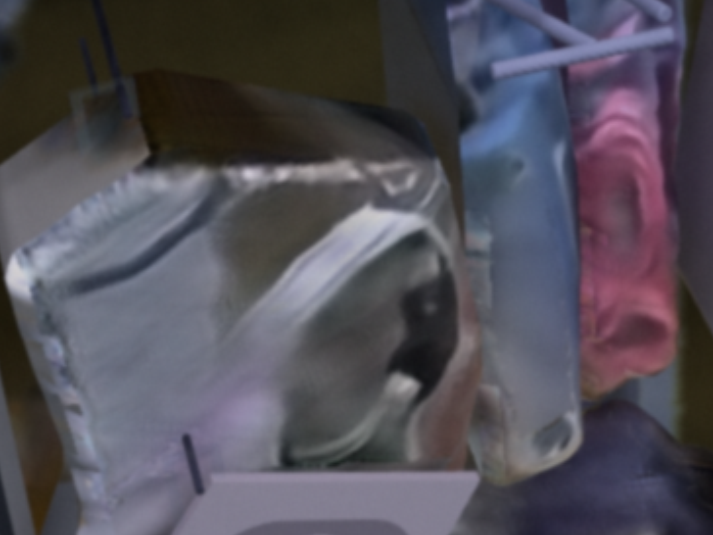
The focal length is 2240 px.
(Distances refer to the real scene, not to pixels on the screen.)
Query: distance from point column 318, row 279 to point column 586, row 140?
Result: 0.119 m
Query: Is point column 104, row 222 less than 0.38 m out from the lens?
Result: Nope
Query: What's the range from the camera to point column 510, row 187?
Result: 0.711 m
Query: how far point column 95, row 477 from point column 510, row 187
Result: 0.160 m
